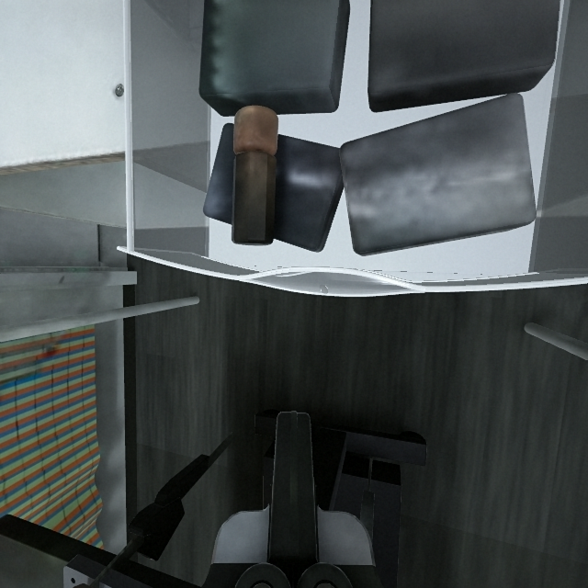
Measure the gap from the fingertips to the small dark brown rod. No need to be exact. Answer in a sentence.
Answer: Measured from the fingertips, the small dark brown rod is 10 centimetres away.
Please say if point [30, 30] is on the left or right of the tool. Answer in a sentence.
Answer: With the gripper as reference, point [30, 30] sits to the left.
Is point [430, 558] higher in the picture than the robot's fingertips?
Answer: No.
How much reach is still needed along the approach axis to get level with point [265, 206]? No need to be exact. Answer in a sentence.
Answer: Ignoring sideways offset, point [265, 206] is ahead of the fingertips along the gripper's axis by 4 centimetres.
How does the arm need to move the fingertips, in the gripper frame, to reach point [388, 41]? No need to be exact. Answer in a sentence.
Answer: To touch point [388, 41], the robot must shift its gripper 3 centimetres to the right, 11 centimetres up and 7 centimetres forward.
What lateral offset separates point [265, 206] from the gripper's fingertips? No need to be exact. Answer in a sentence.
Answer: Centering the tool tip on point [265, 206] calls for a sideways translation of 1 centimetre to the left.
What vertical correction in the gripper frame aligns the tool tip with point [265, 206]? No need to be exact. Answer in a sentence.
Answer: The up/down move of the end effector in its own frame that lines it up with point [265, 206] is 6 centimetres up.
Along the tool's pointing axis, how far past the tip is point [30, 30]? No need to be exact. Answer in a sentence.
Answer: The fingertips would come level with point [30, 30] after a forward move of 18 centimetres.
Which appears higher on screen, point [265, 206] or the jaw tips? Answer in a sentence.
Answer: In the photo, point [265, 206] appears higher than the jaw tips.
